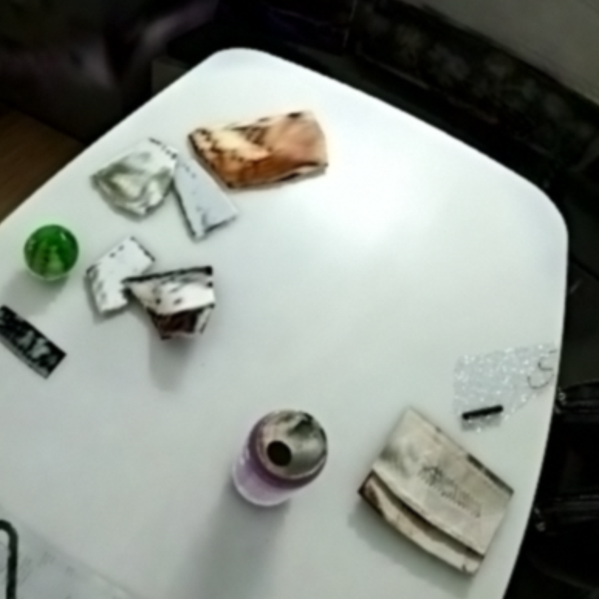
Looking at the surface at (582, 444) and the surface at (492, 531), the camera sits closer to the surface at (492, 531).
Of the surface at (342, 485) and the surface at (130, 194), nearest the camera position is the surface at (342, 485).
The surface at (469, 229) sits seventy-one centimetres from the camera.
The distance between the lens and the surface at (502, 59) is one hundred fifteen centimetres.
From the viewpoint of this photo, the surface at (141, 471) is forty-one centimetres away.
